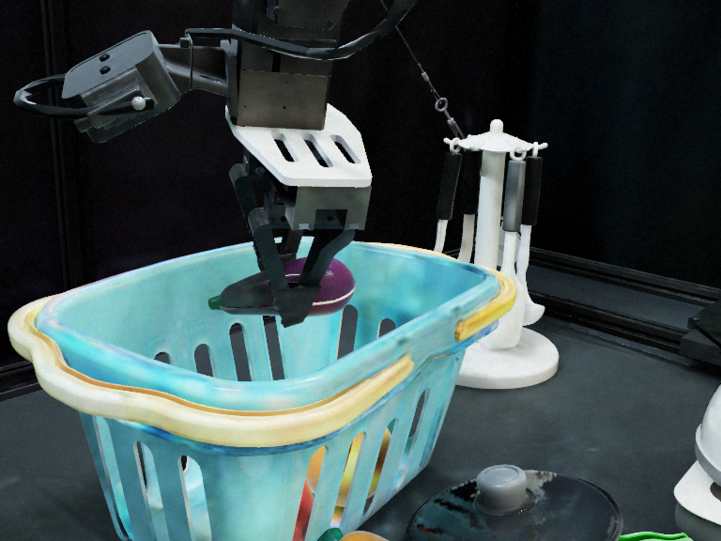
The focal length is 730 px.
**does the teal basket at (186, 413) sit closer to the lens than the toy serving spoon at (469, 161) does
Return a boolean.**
True

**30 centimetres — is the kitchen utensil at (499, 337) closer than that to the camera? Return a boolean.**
False

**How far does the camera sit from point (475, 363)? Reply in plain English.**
The range from the camera to point (475, 363) is 60.9 centimetres.

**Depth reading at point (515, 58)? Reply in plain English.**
The depth of point (515, 58) is 93.4 centimetres.

